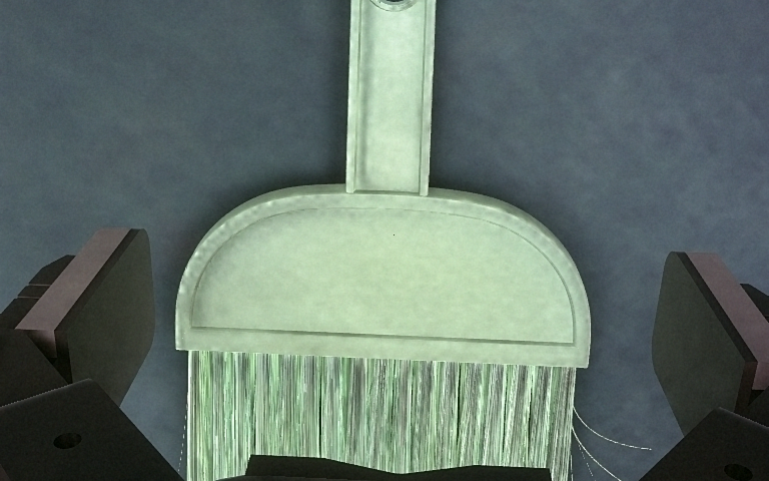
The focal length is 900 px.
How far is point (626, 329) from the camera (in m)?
0.262
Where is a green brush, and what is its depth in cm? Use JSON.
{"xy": [299, 264], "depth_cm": 24.8}
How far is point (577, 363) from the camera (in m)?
0.257
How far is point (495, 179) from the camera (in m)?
0.245
